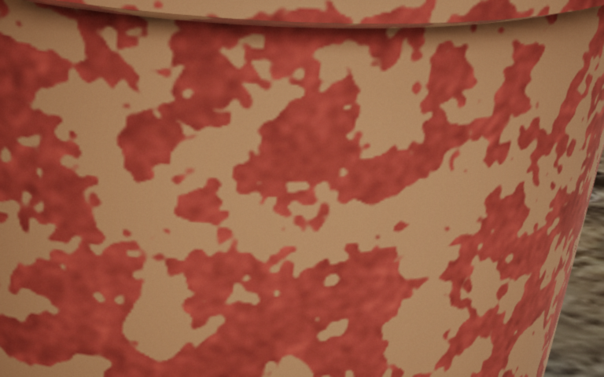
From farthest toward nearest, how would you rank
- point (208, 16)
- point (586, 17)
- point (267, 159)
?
point (586, 17) > point (267, 159) > point (208, 16)

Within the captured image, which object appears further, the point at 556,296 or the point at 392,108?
the point at 556,296

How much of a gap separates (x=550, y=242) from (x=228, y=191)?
3.48 inches

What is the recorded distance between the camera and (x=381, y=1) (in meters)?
0.230

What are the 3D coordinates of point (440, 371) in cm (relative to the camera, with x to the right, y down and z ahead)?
(3.0, 3.9, 28.8)

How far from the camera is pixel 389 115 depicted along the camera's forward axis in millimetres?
249

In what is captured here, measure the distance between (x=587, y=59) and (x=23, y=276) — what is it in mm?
122

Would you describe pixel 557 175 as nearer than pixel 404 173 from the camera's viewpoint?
No

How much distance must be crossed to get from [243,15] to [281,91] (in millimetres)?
20

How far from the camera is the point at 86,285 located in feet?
0.837

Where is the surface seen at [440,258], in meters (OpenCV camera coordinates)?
(0.028, 0.014, 0.272)

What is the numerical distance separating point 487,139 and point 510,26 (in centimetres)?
2.3

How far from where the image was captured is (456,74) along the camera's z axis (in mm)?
252

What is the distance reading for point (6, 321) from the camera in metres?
0.261

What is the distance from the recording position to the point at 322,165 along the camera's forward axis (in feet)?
0.816

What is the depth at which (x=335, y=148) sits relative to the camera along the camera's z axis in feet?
0.814

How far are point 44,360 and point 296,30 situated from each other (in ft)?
0.274

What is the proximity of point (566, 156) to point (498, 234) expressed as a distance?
0.025 meters

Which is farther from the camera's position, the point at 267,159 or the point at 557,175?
the point at 557,175

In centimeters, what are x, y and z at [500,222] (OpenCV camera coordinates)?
(4.1, 0.7, 27.9)

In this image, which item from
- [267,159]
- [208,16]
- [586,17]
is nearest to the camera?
[208,16]

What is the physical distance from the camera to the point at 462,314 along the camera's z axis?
0.932ft

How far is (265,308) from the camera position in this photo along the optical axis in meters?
0.260
